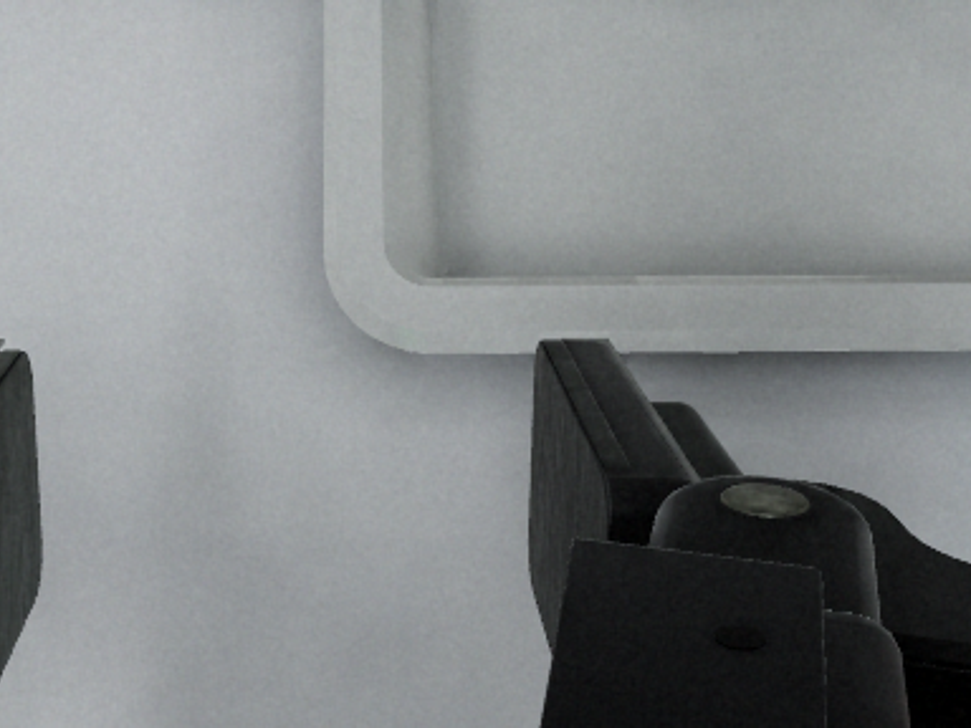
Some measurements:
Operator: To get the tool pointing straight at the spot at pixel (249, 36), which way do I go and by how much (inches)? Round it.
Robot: left by 0, up by 1
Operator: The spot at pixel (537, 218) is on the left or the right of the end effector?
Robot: right
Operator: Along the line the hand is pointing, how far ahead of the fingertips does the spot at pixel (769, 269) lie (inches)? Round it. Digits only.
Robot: 5
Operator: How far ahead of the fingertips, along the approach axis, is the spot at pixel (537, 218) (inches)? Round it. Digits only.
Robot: 5
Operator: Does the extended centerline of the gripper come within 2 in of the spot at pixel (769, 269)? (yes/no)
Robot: no
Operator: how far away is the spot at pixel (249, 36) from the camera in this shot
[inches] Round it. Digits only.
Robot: 11
